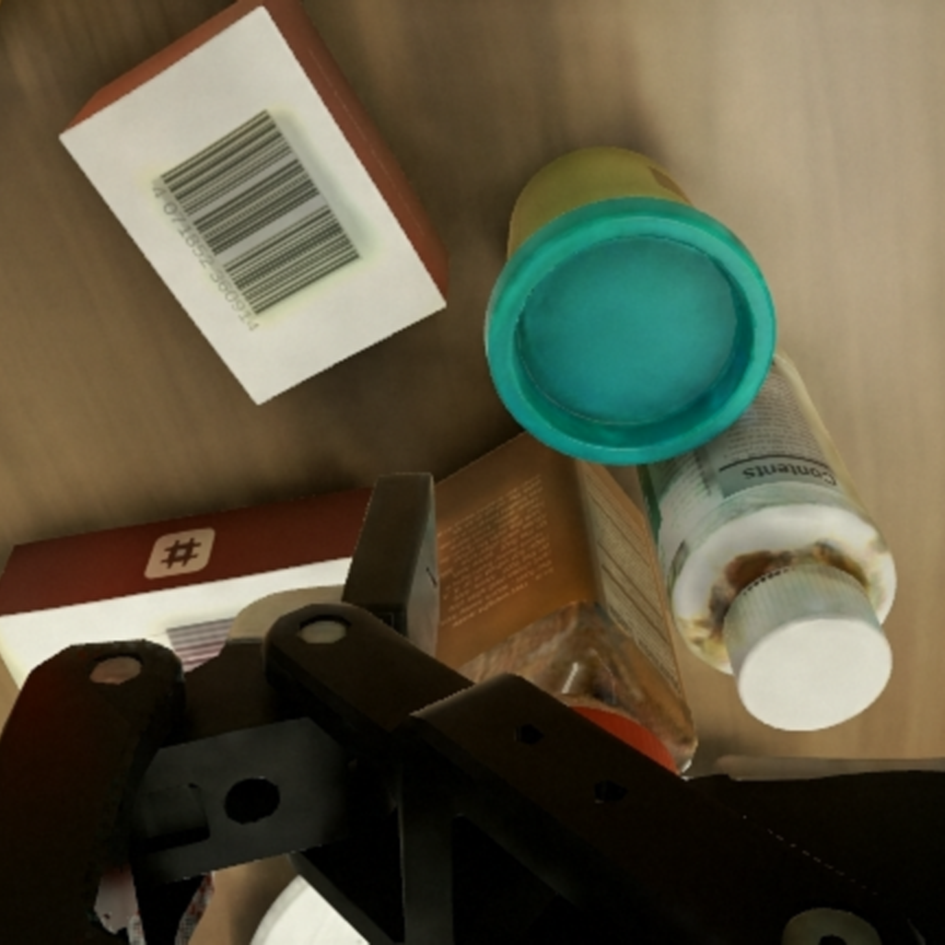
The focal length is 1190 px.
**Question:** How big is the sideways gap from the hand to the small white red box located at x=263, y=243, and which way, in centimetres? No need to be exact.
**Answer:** 8 centimetres to the left.

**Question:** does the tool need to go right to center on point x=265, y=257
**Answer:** Nope.

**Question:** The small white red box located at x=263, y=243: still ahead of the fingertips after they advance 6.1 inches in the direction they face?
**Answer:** Nope.

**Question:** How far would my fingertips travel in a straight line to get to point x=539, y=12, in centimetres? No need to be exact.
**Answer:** 12 centimetres.

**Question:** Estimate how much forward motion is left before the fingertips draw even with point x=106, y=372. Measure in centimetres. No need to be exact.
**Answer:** 10 centimetres.

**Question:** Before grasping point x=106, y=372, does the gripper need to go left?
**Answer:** Yep.

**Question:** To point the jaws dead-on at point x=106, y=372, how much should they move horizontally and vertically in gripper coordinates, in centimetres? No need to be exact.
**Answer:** 12 centimetres to the left and 2 centimetres down.

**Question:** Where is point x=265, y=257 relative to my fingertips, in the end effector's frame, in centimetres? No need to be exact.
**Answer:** 8 centimetres to the left, 2 centimetres up and 7 centimetres forward.

